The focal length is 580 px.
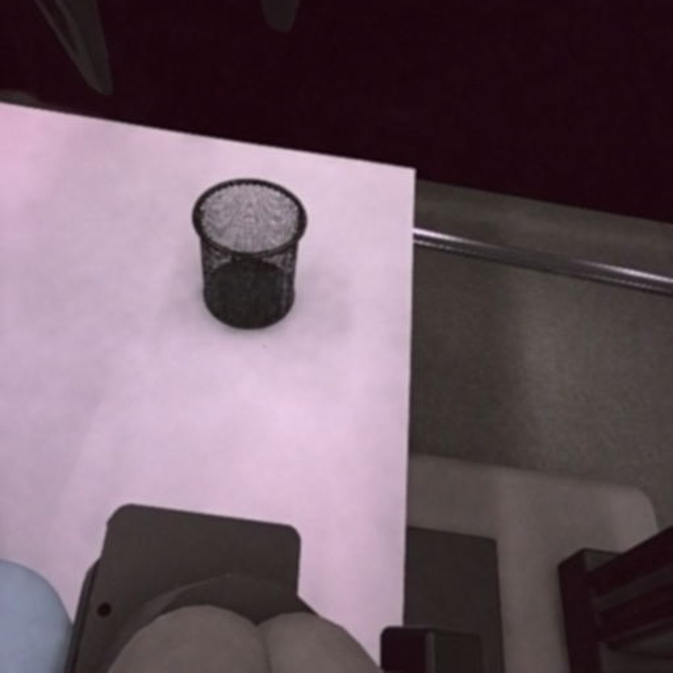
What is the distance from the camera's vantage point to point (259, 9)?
123.9cm

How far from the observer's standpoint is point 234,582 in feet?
0.477

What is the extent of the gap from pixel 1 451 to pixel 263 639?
0.374 metres

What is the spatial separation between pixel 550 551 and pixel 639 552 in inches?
8.82

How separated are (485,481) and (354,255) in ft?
1.711

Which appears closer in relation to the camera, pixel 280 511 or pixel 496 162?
pixel 280 511

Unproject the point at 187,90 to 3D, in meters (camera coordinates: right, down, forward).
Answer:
(-0.359, -0.593, 1.384)

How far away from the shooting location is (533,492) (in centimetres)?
93.1

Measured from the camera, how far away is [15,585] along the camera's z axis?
21.3 cm

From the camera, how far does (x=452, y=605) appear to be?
0.806 m

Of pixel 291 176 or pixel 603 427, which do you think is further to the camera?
pixel 603 427

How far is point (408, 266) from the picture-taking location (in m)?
0.583

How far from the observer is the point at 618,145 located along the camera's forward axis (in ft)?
4.667

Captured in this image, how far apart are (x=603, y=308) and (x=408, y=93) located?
2.401 ft

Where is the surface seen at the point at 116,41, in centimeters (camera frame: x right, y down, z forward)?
(-51.5, -69.0, 134.6)

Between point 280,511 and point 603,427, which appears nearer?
point 280,511

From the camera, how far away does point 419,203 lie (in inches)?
64.37
